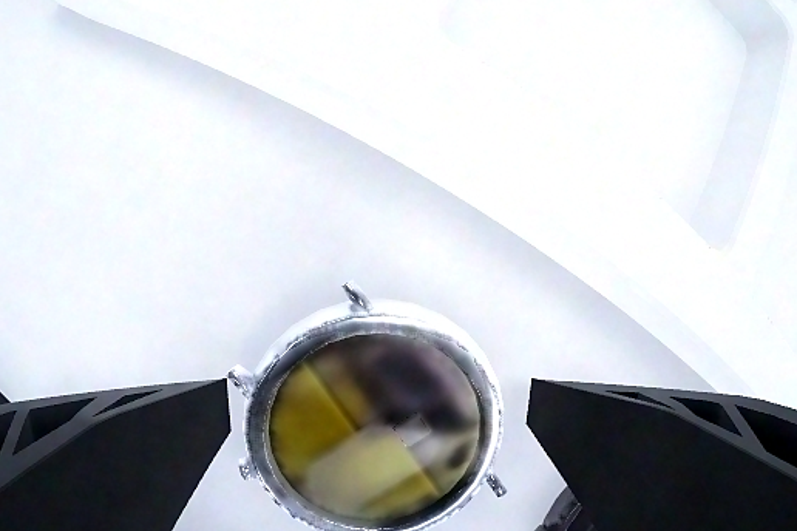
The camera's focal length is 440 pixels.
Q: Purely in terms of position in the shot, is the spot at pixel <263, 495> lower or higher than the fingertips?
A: lower
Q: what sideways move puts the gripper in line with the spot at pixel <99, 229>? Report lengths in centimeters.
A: left: 6.3
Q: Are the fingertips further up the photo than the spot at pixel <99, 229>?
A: no
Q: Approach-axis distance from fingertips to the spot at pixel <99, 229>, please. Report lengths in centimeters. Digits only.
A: 1.1
